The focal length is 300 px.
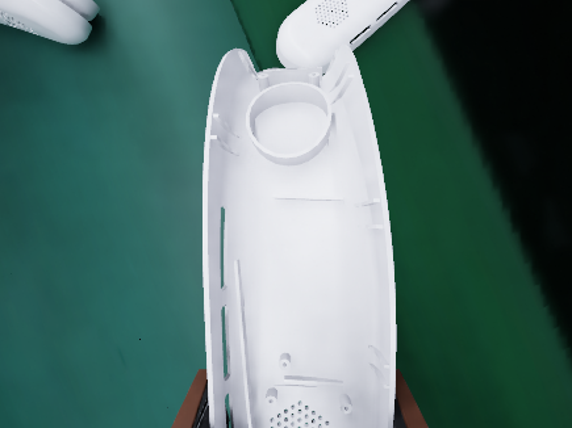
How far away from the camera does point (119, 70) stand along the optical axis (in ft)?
0.82

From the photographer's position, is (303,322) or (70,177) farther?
(70,177)

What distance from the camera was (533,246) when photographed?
23.4 centimetres

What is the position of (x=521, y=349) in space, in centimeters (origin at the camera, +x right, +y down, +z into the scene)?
(19.2, 11.2, 22.1)

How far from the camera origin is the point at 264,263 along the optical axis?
9.5cm

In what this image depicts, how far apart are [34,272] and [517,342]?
386mm

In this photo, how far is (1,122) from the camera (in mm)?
249

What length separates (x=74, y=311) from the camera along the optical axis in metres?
0.22

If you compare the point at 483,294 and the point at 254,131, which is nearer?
the point at 254,131

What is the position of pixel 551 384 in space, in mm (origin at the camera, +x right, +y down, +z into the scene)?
(216, 139, 216)

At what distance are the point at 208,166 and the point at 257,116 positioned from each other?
0.03 metres

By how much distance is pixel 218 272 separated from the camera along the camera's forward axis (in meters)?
0.09

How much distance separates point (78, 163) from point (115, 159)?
0.03 metres

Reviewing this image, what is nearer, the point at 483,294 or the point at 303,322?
the point at 303,322

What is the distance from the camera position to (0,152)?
0.804 feet

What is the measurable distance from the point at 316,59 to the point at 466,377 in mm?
281

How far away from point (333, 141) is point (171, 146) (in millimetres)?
178

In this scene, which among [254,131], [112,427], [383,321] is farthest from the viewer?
[112,427]

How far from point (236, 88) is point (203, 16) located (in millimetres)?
191

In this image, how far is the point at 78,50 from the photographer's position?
0.26 m

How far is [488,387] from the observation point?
21.8 centimetres

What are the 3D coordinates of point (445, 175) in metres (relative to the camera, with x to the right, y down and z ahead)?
(0.133, -0.030, 0.246)

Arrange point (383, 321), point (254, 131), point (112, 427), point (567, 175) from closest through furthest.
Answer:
point (383, 321) → point (254, 131) → point (112, 427) → point (567, 175)
